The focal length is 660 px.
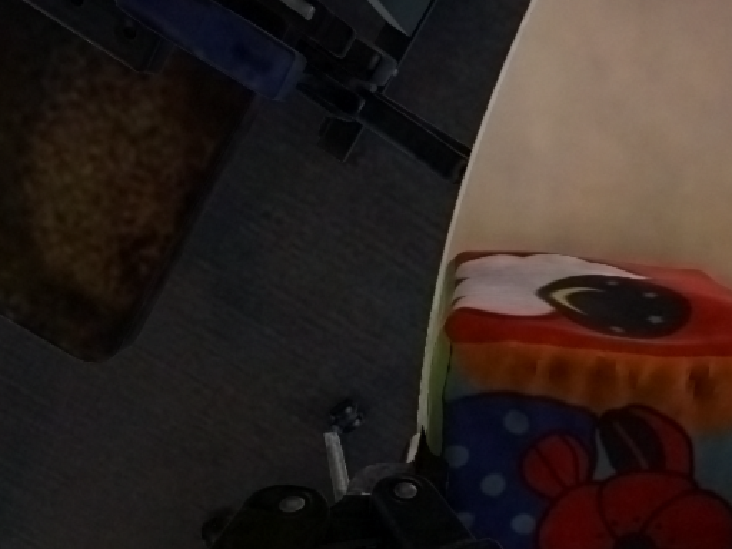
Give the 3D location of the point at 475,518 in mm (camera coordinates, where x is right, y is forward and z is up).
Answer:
(23, 130, -50)

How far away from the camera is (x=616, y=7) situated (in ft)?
0.716

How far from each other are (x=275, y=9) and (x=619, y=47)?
13.2 cm

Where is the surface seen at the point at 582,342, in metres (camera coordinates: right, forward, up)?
(0.041, 0.118, -0.013)

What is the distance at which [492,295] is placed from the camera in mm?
144

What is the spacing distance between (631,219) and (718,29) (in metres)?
0.070

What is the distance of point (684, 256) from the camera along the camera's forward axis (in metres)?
0.231

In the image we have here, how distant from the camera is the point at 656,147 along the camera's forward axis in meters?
0.225

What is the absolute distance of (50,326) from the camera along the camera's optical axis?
1.188 ft

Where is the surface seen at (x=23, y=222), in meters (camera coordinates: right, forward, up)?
(-0.164, 0.352, 0.025)

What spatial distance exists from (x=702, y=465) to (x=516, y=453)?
36mm

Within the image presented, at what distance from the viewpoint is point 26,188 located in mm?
347

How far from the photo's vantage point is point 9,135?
13.50 inches

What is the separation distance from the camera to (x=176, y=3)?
0.263 meters

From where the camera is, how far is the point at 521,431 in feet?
0.400
